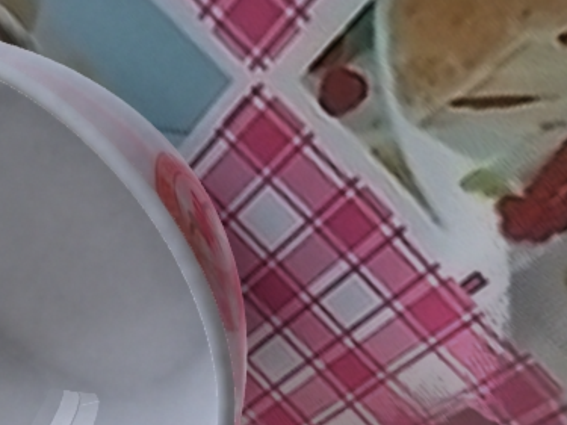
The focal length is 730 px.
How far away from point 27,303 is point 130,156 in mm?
93

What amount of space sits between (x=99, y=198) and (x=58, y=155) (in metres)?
0.014

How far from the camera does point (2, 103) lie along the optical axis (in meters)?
0.160

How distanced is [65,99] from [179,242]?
0.028 meters

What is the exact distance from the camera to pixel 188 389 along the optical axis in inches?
6.54

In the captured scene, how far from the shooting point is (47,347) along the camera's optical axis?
187 mm

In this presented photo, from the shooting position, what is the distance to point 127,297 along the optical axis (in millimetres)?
177

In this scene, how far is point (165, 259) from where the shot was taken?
167 millimetres

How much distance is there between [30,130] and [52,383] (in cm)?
6.7

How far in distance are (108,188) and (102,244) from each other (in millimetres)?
16

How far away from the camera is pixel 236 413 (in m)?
0.124

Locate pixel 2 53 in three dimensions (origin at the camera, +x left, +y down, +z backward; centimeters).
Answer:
(4.4, -2.5, -11.3)

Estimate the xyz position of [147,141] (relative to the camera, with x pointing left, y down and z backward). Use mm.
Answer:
(22, -12, -119)

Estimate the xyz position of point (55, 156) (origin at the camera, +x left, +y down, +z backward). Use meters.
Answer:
(0.053, -0.013, -0.167)

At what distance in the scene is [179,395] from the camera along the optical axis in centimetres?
16.8

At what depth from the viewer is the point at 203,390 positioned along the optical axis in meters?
0.159

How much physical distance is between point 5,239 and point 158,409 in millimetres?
58

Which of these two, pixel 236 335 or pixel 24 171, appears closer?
pixel 236 335

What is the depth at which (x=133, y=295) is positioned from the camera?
176 mm

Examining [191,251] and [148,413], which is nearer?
[191,251]

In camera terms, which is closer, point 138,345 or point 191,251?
point 191,251
